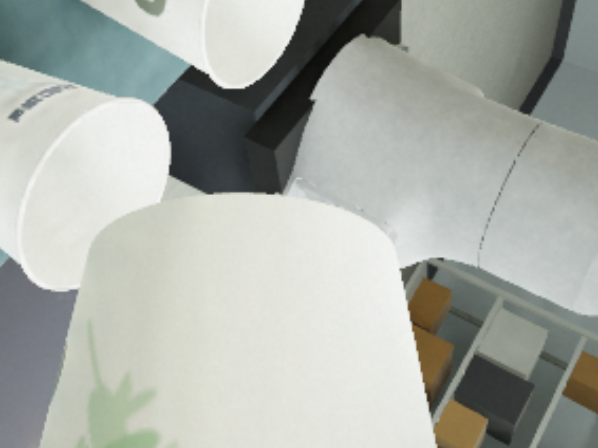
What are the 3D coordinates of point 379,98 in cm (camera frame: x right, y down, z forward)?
(5.4, -8.5, 52.2)

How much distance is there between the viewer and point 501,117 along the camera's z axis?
20.21 inches

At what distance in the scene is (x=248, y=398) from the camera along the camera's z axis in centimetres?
9.5

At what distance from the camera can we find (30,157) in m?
0.241

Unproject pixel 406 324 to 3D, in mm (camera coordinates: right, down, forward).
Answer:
(16, 15, 119)

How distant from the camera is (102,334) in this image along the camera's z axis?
10.6 cm

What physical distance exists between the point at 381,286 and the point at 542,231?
392 millimetres

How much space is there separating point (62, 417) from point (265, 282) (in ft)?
0.105

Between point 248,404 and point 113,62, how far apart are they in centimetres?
30.2

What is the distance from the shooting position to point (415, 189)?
20.19 inches

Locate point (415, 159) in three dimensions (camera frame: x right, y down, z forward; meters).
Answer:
(0.077, -0.043, 0.510)

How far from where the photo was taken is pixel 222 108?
53.1 centimetres

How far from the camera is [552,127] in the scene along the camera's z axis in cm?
51.2

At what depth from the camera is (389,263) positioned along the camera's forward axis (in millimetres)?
121

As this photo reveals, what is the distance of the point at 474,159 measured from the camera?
498 mm
